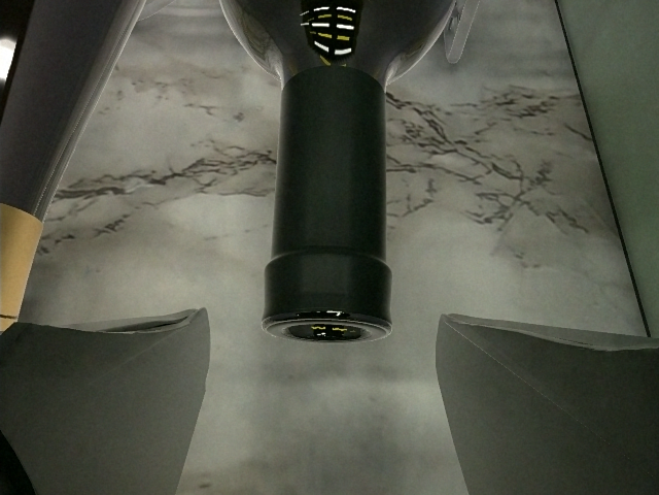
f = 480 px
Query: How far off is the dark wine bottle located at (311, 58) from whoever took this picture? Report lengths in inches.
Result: 4.8
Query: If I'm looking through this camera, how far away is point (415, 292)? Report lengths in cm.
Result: 15.6
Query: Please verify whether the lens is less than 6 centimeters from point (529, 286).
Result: nope
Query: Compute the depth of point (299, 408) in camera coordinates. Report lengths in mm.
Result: 142
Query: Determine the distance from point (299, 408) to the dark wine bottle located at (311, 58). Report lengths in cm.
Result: 9.7
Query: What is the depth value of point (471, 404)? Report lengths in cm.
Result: 8.7
